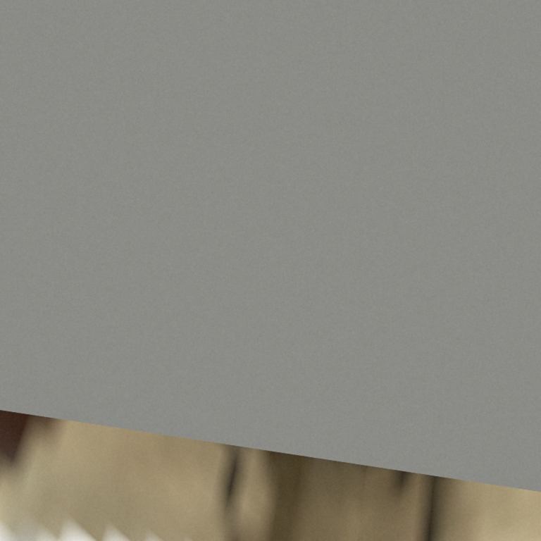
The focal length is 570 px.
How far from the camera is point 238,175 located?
7.254ft

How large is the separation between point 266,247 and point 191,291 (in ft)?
1.296

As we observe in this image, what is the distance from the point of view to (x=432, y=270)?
7.275 ft

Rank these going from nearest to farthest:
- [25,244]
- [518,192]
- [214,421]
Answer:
[518,192]
[25,244]
[214,421]

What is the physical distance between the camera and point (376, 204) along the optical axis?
7.080 ft

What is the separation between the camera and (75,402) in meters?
2.801

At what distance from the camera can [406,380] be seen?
2423 millimetres

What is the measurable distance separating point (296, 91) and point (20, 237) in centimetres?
136.1

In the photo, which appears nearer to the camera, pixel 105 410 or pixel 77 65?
pixel 77 65

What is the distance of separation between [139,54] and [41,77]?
0.418 meters

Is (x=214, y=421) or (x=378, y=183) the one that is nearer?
(x=378, y=183)

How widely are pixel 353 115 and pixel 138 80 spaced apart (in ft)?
2.667

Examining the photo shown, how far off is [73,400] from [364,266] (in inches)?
62.14

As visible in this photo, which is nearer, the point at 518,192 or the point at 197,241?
the point at 518,192

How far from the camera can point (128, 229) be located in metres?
2.386

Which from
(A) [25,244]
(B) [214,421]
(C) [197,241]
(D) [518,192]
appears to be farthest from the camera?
(B) [214,421]

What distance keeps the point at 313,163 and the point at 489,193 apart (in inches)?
25.47

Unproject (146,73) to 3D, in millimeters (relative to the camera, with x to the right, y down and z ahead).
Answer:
(-462, -731, 2124)

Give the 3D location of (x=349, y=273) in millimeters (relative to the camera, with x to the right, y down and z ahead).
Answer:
(314, 13, 2285)

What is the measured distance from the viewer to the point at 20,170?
236.9 centimetres

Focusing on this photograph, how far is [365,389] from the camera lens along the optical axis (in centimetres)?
247.7

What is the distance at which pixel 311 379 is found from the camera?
2506mm

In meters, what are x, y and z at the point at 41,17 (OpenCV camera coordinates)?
(-0.848, -0.934, 2.115)
